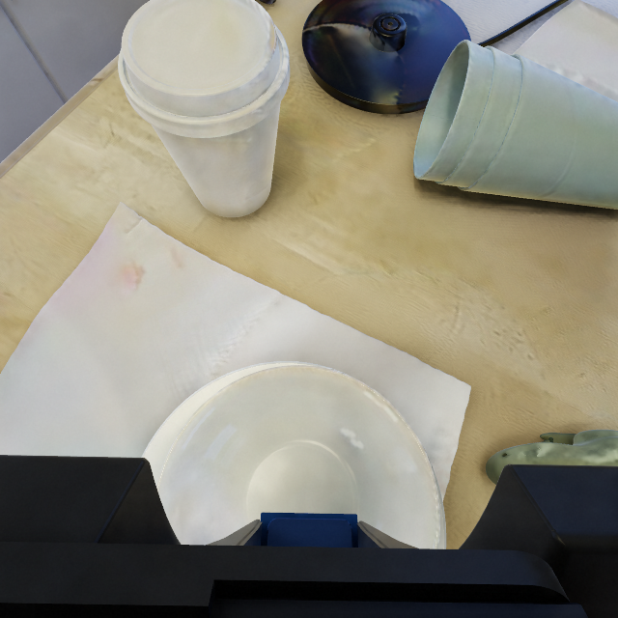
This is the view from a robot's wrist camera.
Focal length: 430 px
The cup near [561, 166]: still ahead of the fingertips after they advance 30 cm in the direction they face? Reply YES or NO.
NO.
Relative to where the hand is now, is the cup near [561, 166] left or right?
Right.
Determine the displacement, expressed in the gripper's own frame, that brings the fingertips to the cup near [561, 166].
Right: 16.1 cm; up: 10.4 cm; forward: 18.1 cm.
